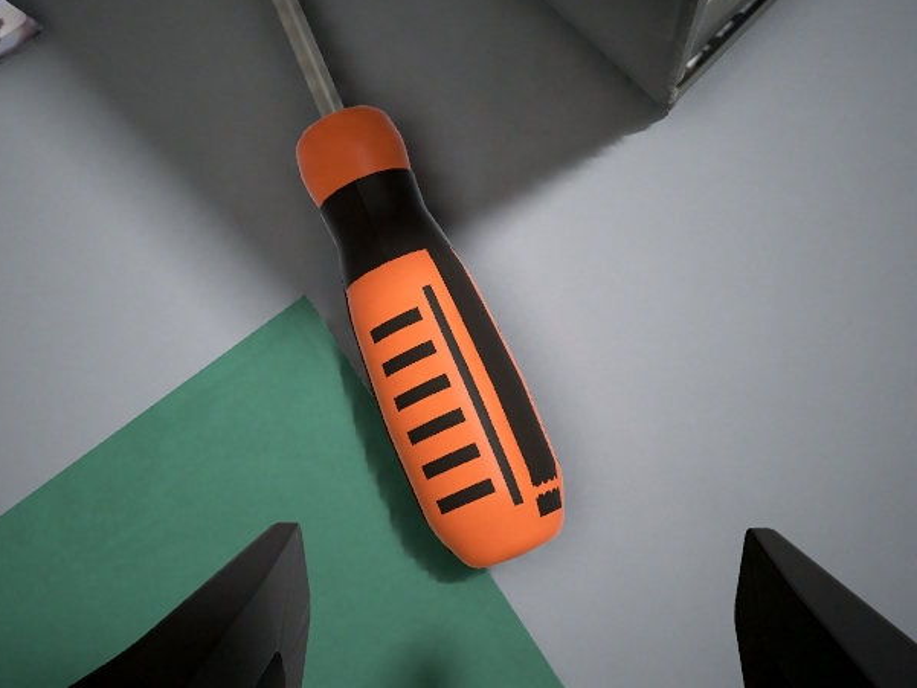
how much do i slide the jaws over and up or down so they're lined up on point (12, 668)
1. left: 115mm / down: 107mm
2. left: 115mm / up: 107mm
3. right: 115mm / up: 107mm
4. right: 115mm / down: 107mm
1
What lateral offset do the fingertips have to make up to be aligned with the orange screwdriver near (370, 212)?
1. right: 30mm
2. left: 30mm
2
how far till the fingertips are even with the orange screwdriver
1. 198mm
2. 106mm
2
